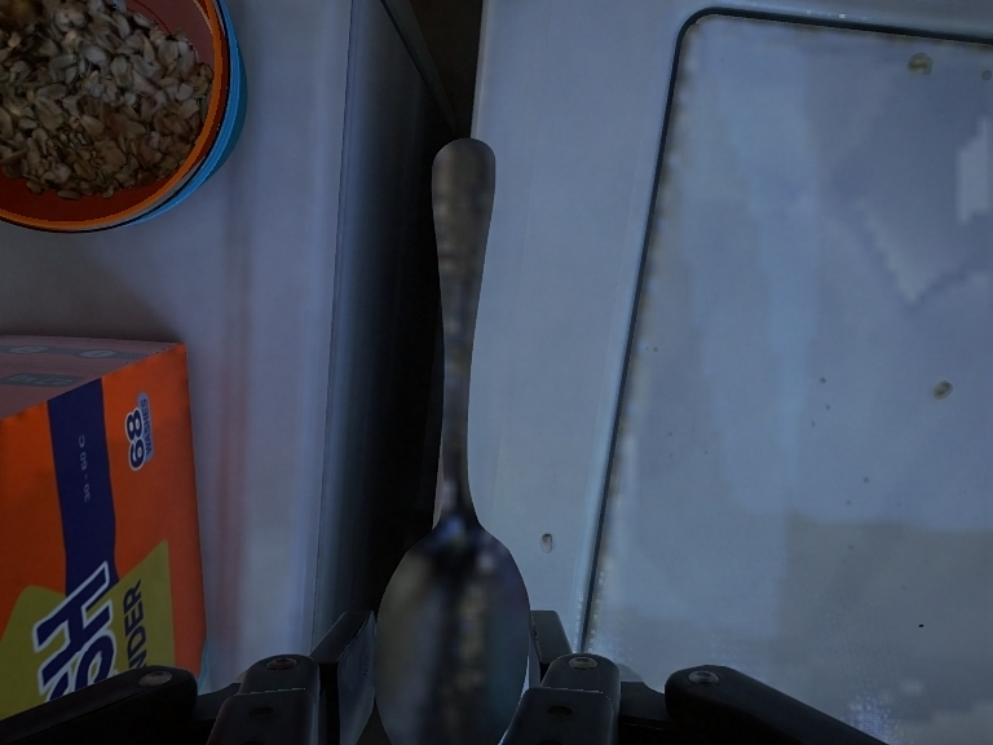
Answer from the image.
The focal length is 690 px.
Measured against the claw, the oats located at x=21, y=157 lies left.
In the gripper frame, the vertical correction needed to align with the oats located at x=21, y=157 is 151 mm up.
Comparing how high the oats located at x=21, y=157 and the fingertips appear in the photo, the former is higher.
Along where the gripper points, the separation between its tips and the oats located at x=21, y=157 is 87 mm.
